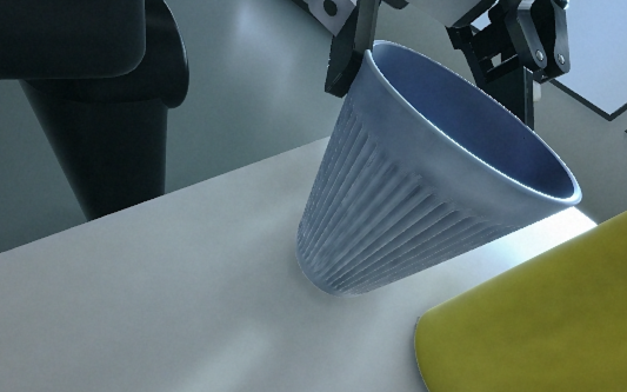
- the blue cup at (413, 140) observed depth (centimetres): 5.7
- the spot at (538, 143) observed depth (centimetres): 9.1
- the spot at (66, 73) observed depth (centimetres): 19.3
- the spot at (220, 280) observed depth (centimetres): 13.9
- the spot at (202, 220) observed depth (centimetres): 15.7
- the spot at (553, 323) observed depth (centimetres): 9.0
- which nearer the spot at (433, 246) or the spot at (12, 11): spot at (433, 246)
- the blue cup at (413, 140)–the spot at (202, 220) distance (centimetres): 13.6
